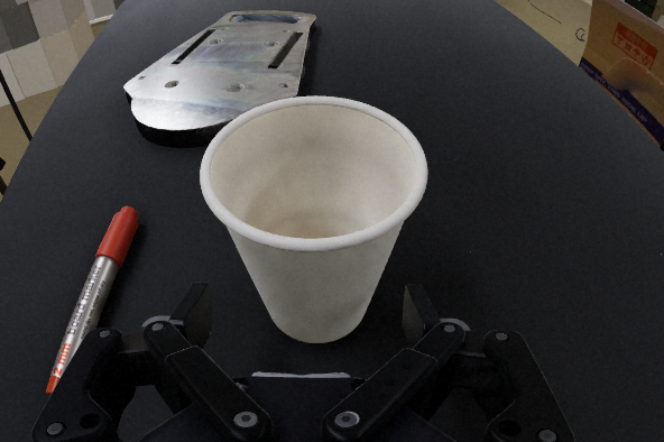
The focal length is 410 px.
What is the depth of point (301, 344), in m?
0.219
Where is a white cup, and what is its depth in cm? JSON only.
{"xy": [288, 214], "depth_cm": 22.7}
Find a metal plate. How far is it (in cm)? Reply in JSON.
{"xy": [192, 77], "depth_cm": 37.5}
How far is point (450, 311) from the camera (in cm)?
23.1
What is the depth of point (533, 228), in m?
0.272
